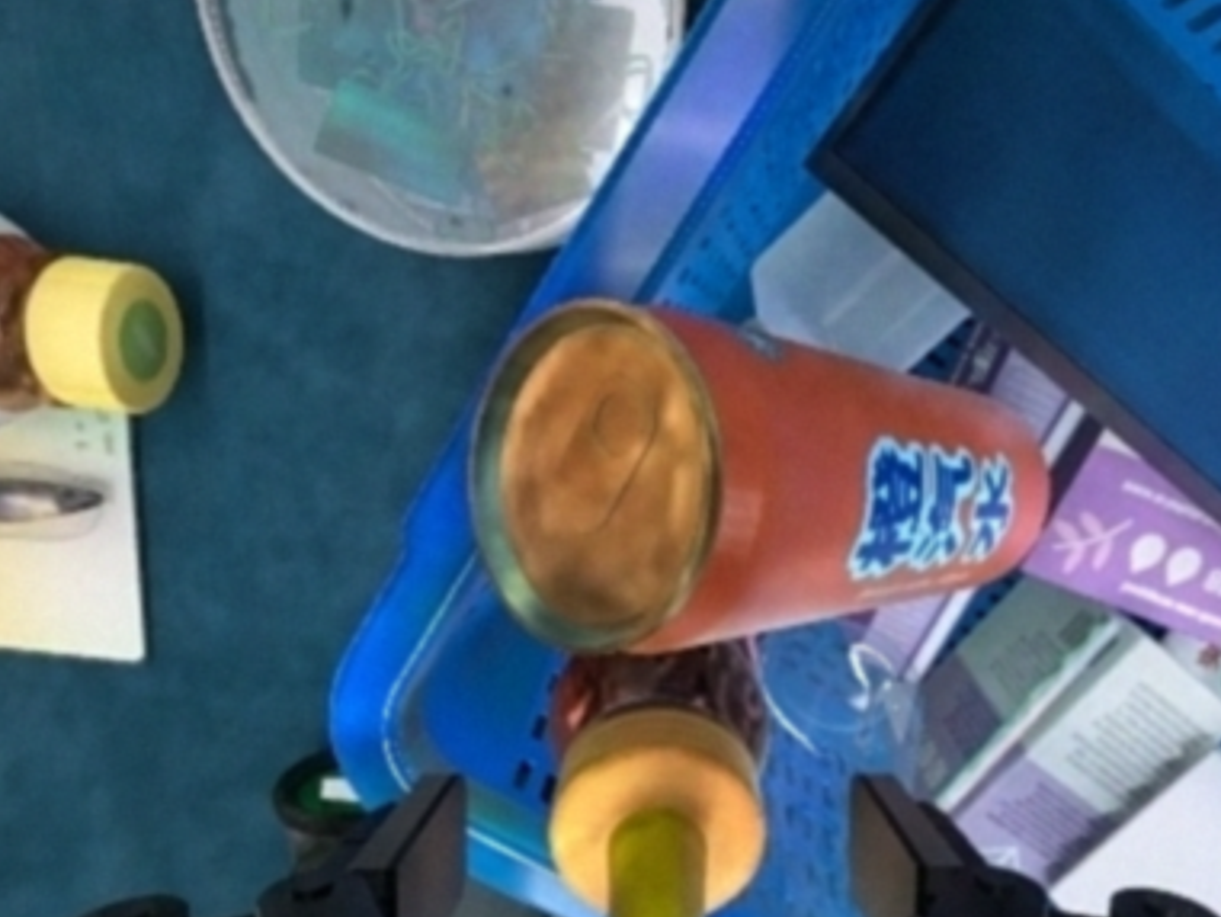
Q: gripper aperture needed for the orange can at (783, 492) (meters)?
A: I'd put it at 0.048 m.
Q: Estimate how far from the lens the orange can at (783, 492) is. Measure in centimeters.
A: Estimated at 11.7 cm.
